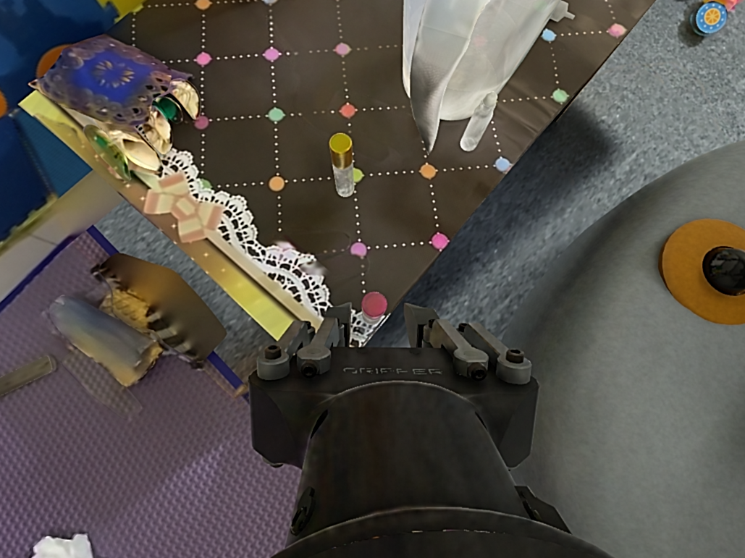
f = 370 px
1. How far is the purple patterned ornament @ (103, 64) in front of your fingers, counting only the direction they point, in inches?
about 5.8 inches
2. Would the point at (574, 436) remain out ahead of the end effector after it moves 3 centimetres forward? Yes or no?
yes
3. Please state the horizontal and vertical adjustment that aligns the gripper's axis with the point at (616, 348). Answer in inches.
right: 8.1 inches; down: 2.2 inches
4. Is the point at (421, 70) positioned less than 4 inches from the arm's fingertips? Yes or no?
no
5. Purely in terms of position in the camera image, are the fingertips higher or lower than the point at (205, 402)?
higher
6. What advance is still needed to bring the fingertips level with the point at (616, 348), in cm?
about 7.0 centimetres
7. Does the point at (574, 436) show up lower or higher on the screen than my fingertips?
lower
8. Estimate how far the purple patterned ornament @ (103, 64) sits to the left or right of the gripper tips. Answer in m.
left: 0.250 metres
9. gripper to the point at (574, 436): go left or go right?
right
